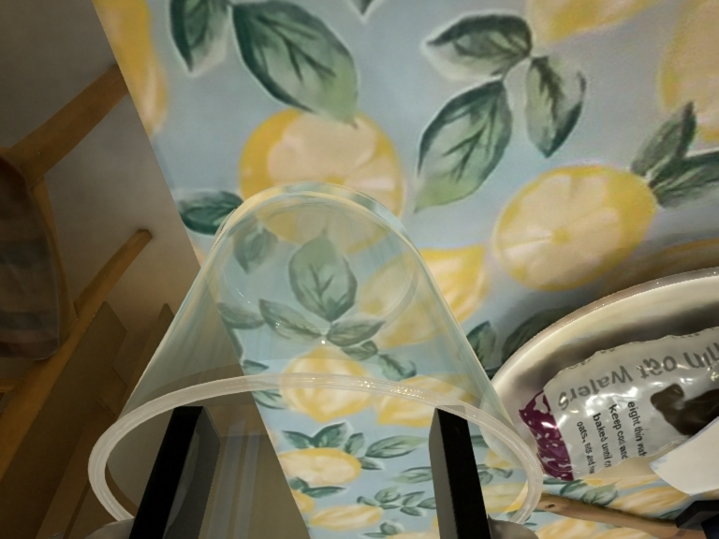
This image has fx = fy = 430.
How far off is the chair near [32, 270] from whoever took this picture? Roughly is fine.
Answer: Roughly 0.63 m.
What's the straight distance from the chair near [32, 270] over to the point at [680, 109]? Roughly is fine.
Answer: They're about 0.77 m apart.
Find the real distance, not the image one, between the point at [598, 5] and the point at [615, 279]. Roughly is fine.
Answer: Approximately 0.14 m.
Distance, the point at [409, 212] to the point at [579, 131]? Roughly is fine.
Answer: approx 0.08 m
